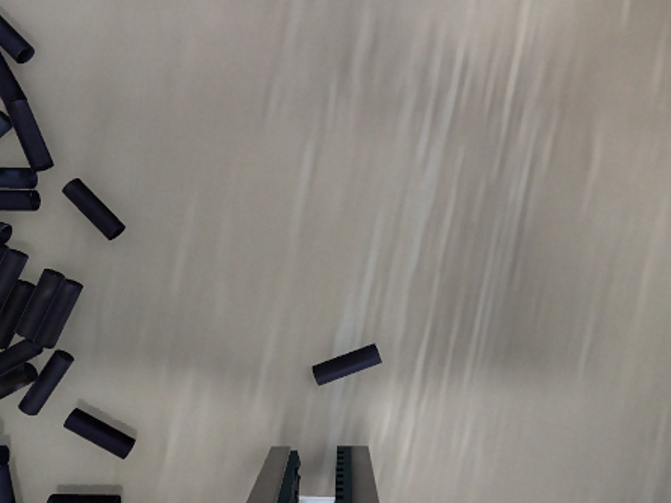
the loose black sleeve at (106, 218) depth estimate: 7 in
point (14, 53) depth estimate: 7 in
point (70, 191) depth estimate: 7 in
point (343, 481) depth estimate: 5 in
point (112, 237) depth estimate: 7 in
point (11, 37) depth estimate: 7 in
